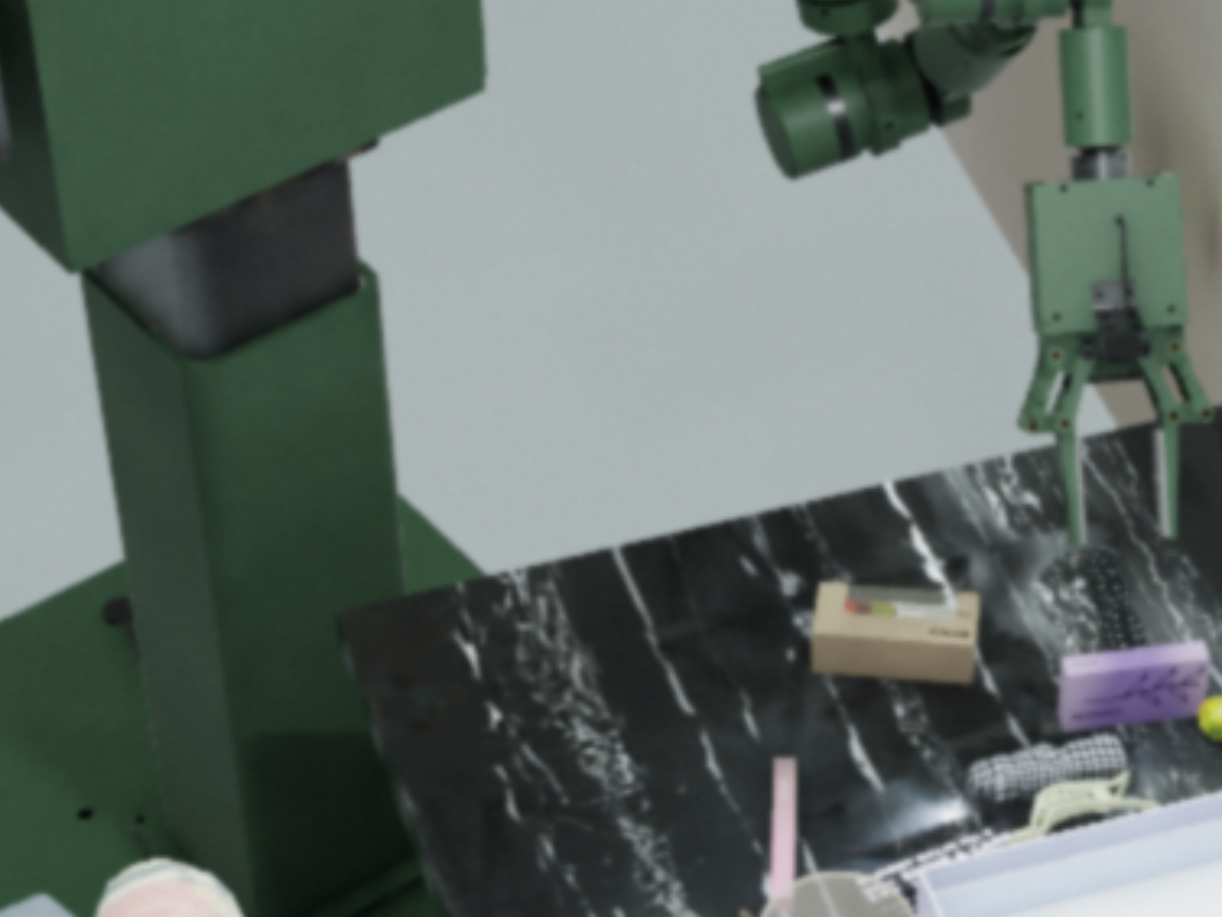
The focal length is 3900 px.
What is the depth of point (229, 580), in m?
2.548
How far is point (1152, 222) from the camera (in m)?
2.404
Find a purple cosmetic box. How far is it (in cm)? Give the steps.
Location: (1109, 681)
Endpoints: (1059, 694), (1208, 677)
Size in the image = √((1208 - 1059)² + (694 - 677)²) = 150 px
True size ≈ 9.3 cm
Depth = focal length × true size / size in the image = 3900 × 9.3 / 150 = 241.8 cm
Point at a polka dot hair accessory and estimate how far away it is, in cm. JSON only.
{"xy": [1109, 593], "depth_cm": 247.1}
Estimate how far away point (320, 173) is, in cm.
241.3
